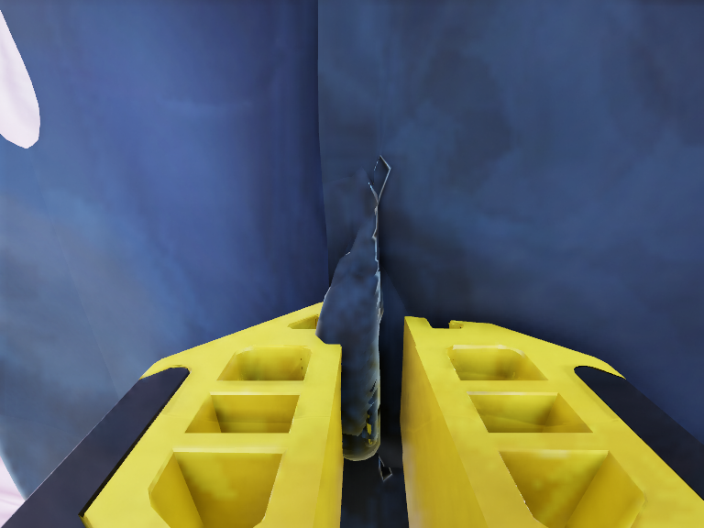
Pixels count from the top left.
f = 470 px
Query: What's the 3D distance the spot at [408, 127] to the spot at [562, 162]?
Result: Approx. 1 inch.
Query: So how far away from us is the spot at [373, 462] in this picture?
Result: Approx. 4 inches.
Query: How far away from the viewer does the spot at [408, 127] sit?
Result: Approx. 3 inches.
Query: Camera distance of the spot at [266, 257]?
Result: Approx. 5 inches.
Query: How far does the spot at [562, 162] lie from the point of view of this shot?
Result: Approx. 3 inches.
Query: How far away does the spot at [538, 165] sit from the point where this was shot?
Result: Approx. 3 inches.
